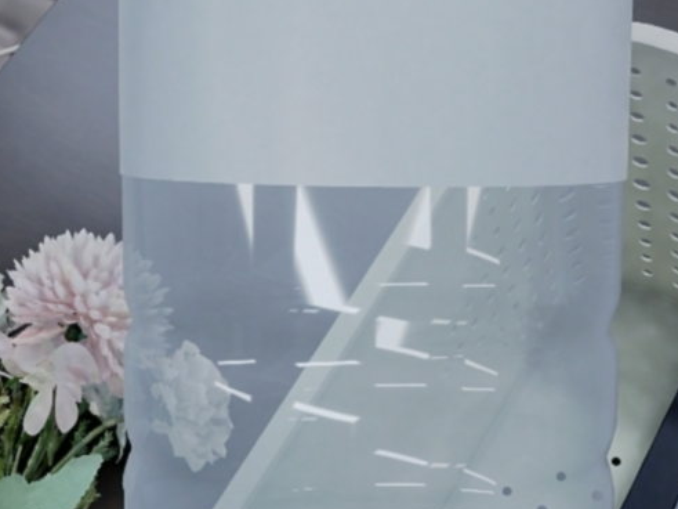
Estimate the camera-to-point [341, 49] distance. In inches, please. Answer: about 4.4 inches
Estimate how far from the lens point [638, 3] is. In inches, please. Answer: about 20.1 inches
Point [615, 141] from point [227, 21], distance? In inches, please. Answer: about 1.8 inches
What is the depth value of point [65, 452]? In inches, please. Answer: about 18.7 inches
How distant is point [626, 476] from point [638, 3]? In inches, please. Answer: about 8.5 inches
